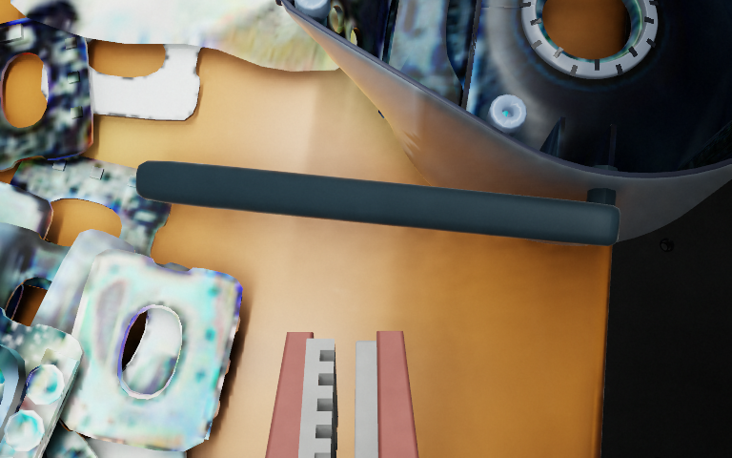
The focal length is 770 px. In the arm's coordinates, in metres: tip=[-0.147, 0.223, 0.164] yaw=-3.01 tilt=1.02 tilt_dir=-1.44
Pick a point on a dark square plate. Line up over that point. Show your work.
Dark square plate: at (62, 119)
Going straight down, the gripper lands at: (353, 402)
Error right in the image ≈ -0.091 m
Error up in the image ≈ 0.084 m
Image right, in the arm's axes = (cos(yaw), sin(yaw)) = (cos(-3.01), sin(-3.01)) = (-0.991, -0.131)
Image up, in the arm's axes = (-sin(yaw), cos(yaw)) = (0.131, -0.991)
Move = error right × image right + error up × image up = -0.091 × (-0.991, -0.131) + 0.084 × (0.131, -0.991) = (0.101, -0.071) m
Goal = tip + move = (-0.147, 0.223) + (0.101, -0.071) = (-0.046, 0.152) m
Distance to move = √(0.101² + (-0.071)²) = 0.123 m
Lined up before the move (within 0.02 m)? 0.123 ≥ 0.02, so no
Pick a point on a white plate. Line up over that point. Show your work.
White plate: at (120, 95)
Going straight down, the gripper lands at: (353, 402)
Error right in the image ≈ -0.074 m
Error up in the image ≈ 0.094 m
Image right, in the arm's axes = (cos(yaw), sin(yaw)) = (cos(-3.01), sin(-3.01)) = (-0.991, -0.131)
Image up, in the arm's axes = (-sin(yaw), cos(yaw)) = (0.131, -0.991)
Move = error right × image right + error up × image up = -0.074 × (-0.991, -0.131) + 0.094 × (0.131, -0.991) = (0.086, -0.083) m
Goal = tip + move = (-0.147, 0.223) + (0.086, -0.083) = (-0.061, 0.140) m
Distance to move = √(0.086² + (-0.083)²) = 0.120 m
Lined up before the move (within 0.02 m)? 0.120 ≥ 0.02, so no
